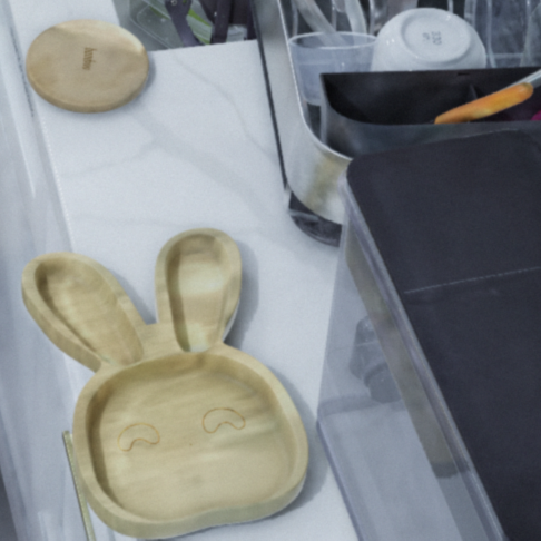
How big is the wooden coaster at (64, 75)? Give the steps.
Actual span ≈ 9.7 cm
Edge pixels: (25, 66), (148, 66)
Apparent span = 148 - 25 = 123 px
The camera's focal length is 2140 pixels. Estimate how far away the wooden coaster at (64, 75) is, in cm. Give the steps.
Distance = focal length · actual span / apparent span = 2140 · 9.7 / 123 = 168.8 cm
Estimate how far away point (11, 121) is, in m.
1.924
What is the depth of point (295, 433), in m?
1.432
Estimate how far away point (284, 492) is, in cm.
140.0
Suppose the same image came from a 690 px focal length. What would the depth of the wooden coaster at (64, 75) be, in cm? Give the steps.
Distance = focal length · actual span / apparent span = 690 · 9.7 / 123 = 54.4 cm
